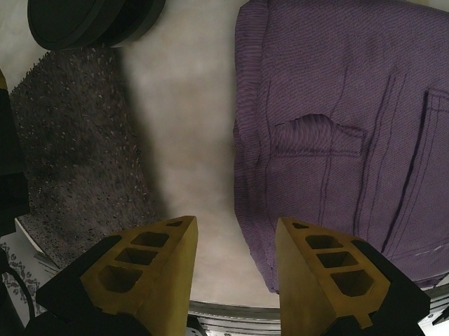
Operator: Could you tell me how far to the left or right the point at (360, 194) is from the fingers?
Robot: 7.0 centimeters right, roughly.
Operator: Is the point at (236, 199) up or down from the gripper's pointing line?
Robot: To aim directly at the point at (236, 199), the end effector must shift, in its own frame, down.
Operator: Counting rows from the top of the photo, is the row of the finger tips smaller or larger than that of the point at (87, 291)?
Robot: The row number is smaller for the finger tips.
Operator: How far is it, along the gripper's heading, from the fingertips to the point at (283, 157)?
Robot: Looks like 2.7 centimeters.
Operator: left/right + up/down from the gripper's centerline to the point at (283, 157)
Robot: Move the gripper 2.1 centimeters right and 2.1 centimeters up.
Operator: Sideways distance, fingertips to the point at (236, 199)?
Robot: 0.1 centimeters left or so.
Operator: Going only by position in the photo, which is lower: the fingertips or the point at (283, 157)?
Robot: In the photo, the fingertips appear lower than the point at (283, 157).
